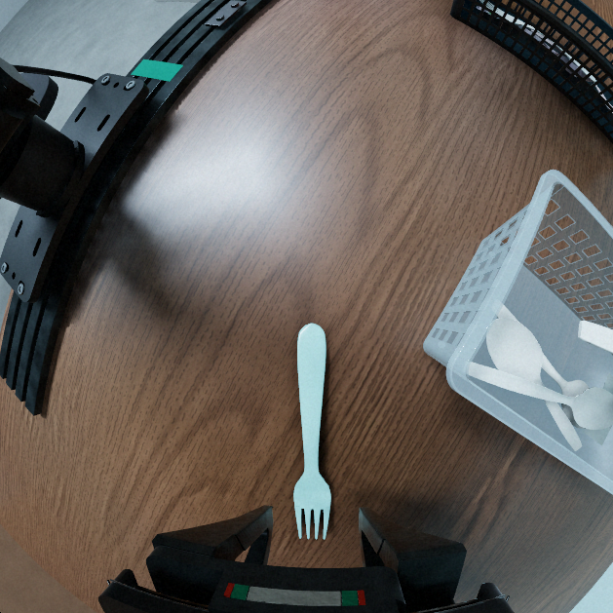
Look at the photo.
Q1. So if I just push forward from here, do I pass within 0.034 metres of the mint green fork at x=310, y=398?
A1. No

Q2. Quick check: fingertips to the plastic spoon at x=594, y=404, along the approach axis, how far in metres?
A2. 0.050

Q3. How far is it from the fingertips to the spot at x=90, y=394 in metres?
A3. 0.207

Q4. Given the gripper's current pointing direction, how far ahead of the fingertips is the spot at x=100, y=192 in metres?
A4. 0.046

